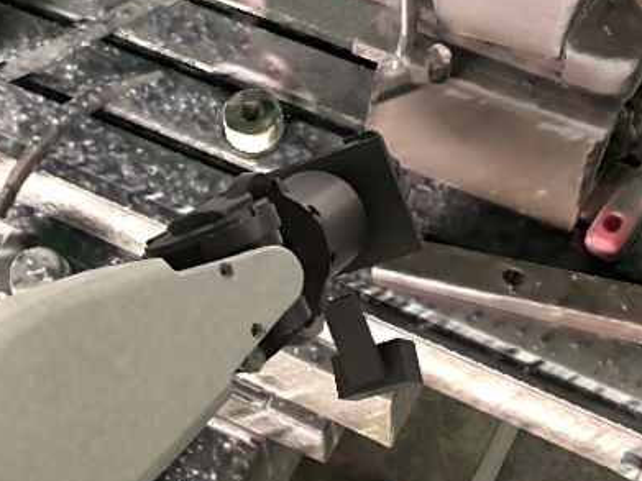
Prompt: The thin curved rod seen at x=30, y=155 or the surface at x=110, y=322: which one is farther away from the camera?
Response: the thin curved rod seen at x=30, y=155

Prompt: Is the red handled screwdriver seen at x=608, y=225 more than 500 mm from where the picture was taken? Reply YES or NO.
Response: YES

Prompt: Find the depth of the metal bar seen at x=531, y=293. Give it in mm.
Response: 872 mm

Prompt: Looking from the camera, how much further away is the short hollow cylinder seen at x=250, y=140 than the surface at x=550, y=27? Give it in mm.
Response: 138 mm

